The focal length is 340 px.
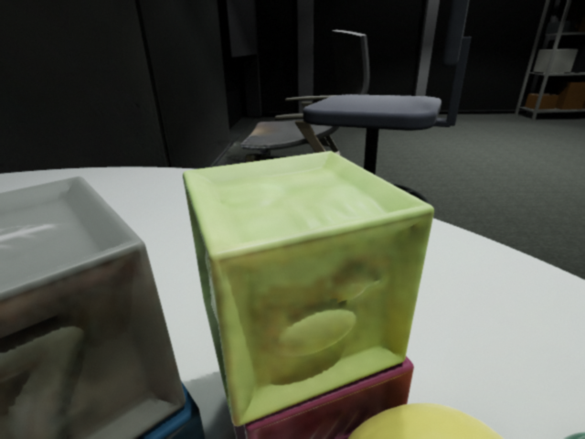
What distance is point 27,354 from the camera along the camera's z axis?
0.205ft

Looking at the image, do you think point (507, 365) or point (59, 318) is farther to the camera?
point (507, 365)

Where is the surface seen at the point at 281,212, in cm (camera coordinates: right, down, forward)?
(-0.3, -0.2, 8.7)

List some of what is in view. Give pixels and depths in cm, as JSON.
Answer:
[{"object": "light green cube", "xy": [340, 251], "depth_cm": 7.9}, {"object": "swivel chair", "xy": [351, 112], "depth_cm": 109.4}]

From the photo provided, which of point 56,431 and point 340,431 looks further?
point 340,431

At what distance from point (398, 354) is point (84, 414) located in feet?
0.27

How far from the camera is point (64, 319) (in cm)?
6.6

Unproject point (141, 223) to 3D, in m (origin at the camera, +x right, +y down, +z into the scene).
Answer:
(-0.138, 0.004, 0.308)

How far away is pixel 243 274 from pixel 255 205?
0.080 ft

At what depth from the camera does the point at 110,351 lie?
0.08 metres

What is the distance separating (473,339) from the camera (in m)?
0.18

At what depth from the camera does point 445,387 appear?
0.511 feet

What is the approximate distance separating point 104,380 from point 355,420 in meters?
0.08

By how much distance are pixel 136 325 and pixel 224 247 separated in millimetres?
31

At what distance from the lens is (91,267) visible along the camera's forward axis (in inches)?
2.50

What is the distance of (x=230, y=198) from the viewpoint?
0.10 meters

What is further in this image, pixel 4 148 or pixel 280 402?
pixel 4 148

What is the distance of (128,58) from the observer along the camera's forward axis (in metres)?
1.56
